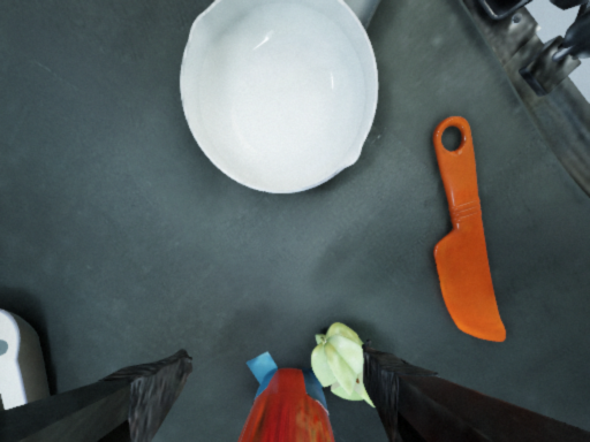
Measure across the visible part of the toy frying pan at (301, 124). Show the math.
Actual size ≈ 11.9 cm
Edges: (181, 96), (377, 96)
Apparent size = 377 - 181 = 196 px
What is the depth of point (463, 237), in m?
0.17
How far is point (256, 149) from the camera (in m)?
0.16
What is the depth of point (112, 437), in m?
0.06
